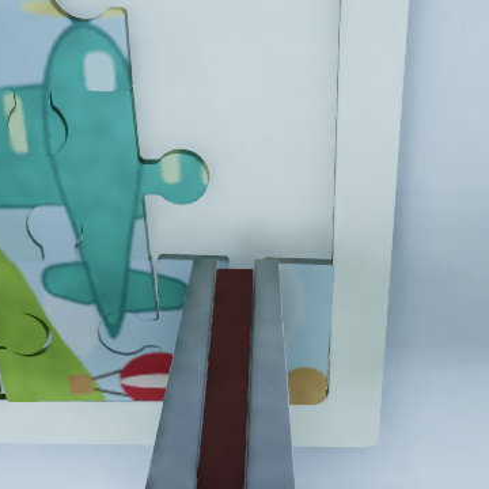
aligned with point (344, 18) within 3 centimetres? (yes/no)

no

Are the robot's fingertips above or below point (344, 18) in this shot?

below

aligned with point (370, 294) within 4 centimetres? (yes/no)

yes

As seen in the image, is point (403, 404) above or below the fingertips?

below

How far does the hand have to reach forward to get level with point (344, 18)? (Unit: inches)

0.7 inches

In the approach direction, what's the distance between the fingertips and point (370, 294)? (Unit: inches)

0.3 inches

